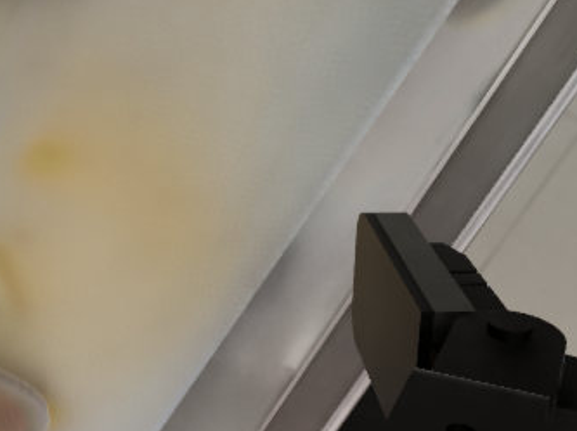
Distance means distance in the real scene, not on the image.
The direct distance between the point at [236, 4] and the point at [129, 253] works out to 7cm.
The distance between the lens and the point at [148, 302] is 24cm.
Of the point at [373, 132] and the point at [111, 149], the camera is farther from the point at [373, 132].
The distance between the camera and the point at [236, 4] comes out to 21cm.
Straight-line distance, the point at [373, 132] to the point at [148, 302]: 7cm.
